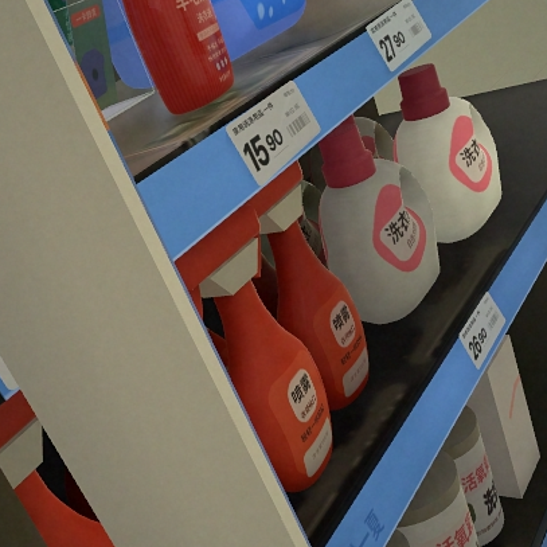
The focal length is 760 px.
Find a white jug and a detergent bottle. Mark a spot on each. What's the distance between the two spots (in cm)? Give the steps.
White jug: pixel (363, 233), depth ≈ 65.8 cm
Detergent bottle: pixel (182, 70), depth ≈ 47.9 cm
Gap in the image plane ≈ 17.4 cm
Depth gap = 65.8 - 47.9 = 17.9 cm
Straight-line distance = sqrt(gap in the image plane^2 + depth gap^2) = sqrt(17.4^2 + 17.9^2) = 25.0 cm
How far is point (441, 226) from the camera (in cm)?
78.9
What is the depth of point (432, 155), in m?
0.759
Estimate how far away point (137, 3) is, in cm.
46.6
